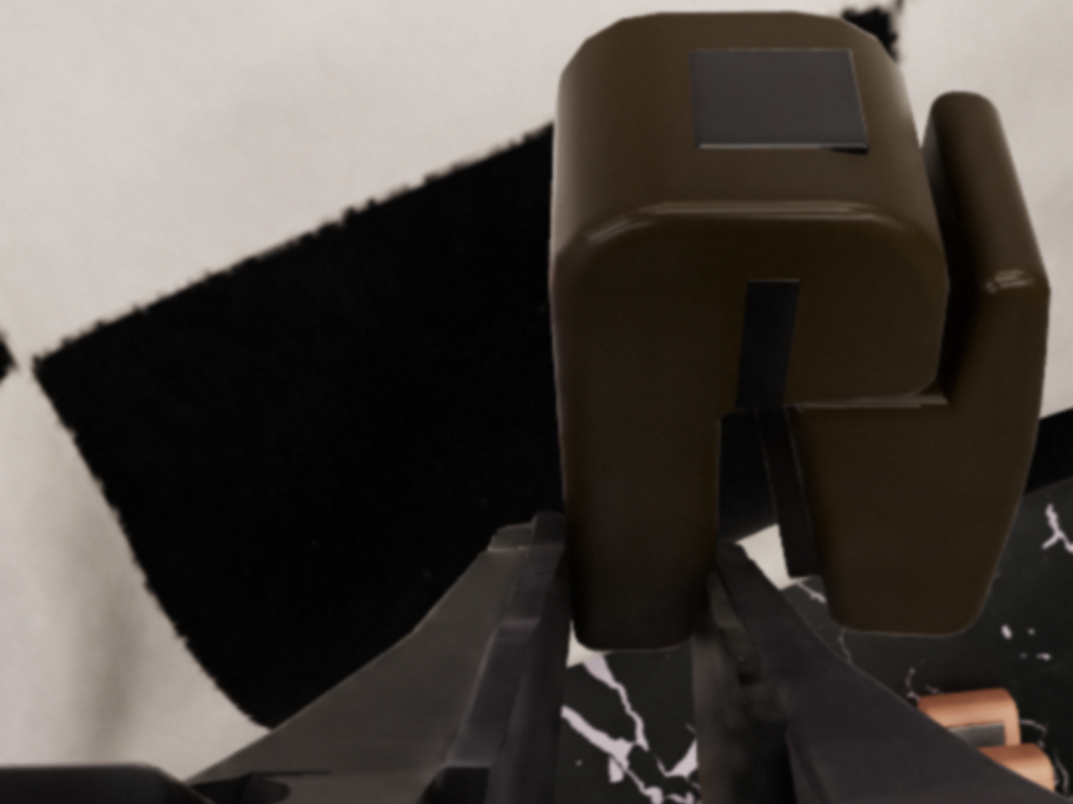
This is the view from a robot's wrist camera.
Q: Depth to the dark brown stapler @ (920,375), please.
(a) 2.6 cm
(b) 10.7 cm
(c) 5.3 cm
(d) 1.3 cm
A: (b) 10.7 cm
Q: Width of the dark brown stapler @ (920,375) greater than 6 cm?
(a) Yes
(b) No
A: (b) No
